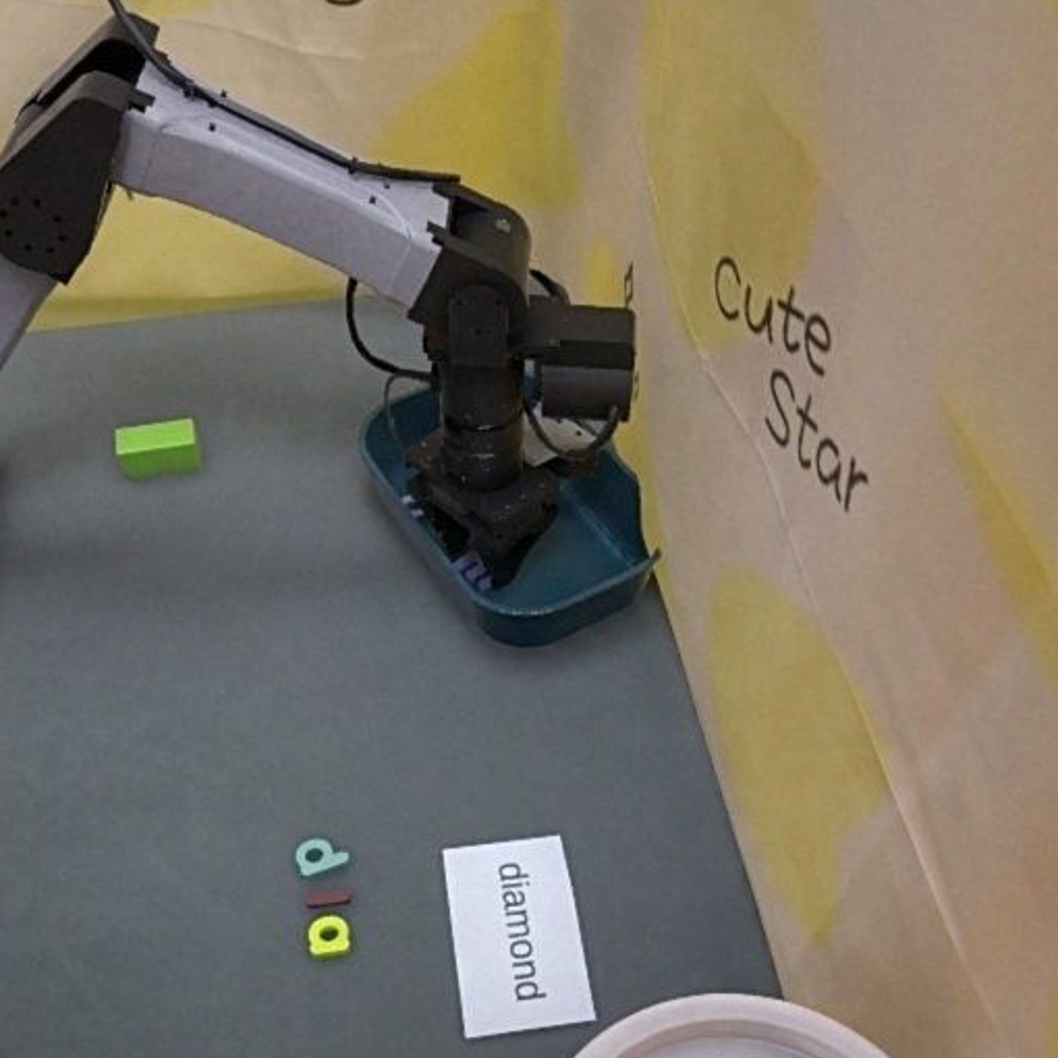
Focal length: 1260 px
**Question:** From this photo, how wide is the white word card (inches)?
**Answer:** About 3.1 inches

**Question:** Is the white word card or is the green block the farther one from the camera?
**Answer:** The green block

